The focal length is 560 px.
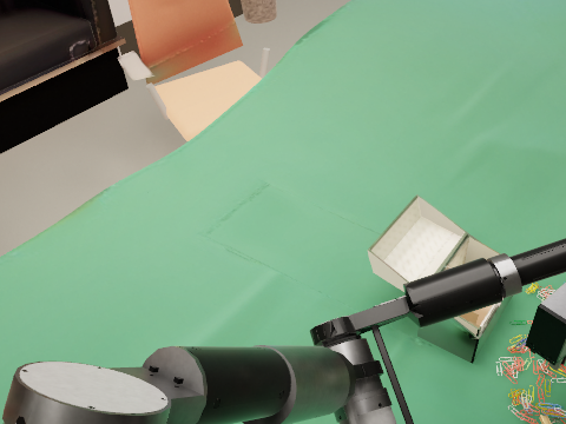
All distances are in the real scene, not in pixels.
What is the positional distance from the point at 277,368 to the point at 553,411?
619 mm

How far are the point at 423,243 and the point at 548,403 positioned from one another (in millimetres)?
316

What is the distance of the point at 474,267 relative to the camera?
623mm

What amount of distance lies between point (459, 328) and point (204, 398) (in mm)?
652

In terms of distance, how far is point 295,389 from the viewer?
0.440 meters

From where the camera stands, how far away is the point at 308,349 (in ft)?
1.670

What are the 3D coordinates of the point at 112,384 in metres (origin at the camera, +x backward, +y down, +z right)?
(-0.309, 0.097, -0.095)

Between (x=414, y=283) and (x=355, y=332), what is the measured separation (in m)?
0.087

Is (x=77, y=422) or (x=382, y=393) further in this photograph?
(x=382, y=393)

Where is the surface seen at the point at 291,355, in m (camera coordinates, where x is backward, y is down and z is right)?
(-0.464, 0.119, 0.007)

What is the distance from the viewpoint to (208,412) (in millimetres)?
348

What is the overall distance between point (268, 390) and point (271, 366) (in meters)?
0.020

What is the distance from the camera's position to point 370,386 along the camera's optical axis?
60.0cm

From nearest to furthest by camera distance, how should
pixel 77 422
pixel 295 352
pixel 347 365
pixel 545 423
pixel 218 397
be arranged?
pixel 77 422, pixel 218 397, pixel 295 352, pixel 347 365, pixel 545 423

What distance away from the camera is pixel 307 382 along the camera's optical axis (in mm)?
458

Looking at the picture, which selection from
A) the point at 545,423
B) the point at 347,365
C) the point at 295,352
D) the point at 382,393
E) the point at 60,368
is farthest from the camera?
the point at 545,423

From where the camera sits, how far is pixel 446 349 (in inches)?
37.50

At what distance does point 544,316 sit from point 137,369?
0.557 meters

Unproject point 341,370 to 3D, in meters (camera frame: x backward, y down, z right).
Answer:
(-0.527, 0.149, 0.055)

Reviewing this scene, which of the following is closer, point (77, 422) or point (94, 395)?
point (77, 422)

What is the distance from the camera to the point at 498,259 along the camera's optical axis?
0.627 meters

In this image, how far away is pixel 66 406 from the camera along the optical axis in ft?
0.846

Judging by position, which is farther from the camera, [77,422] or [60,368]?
[60,368]
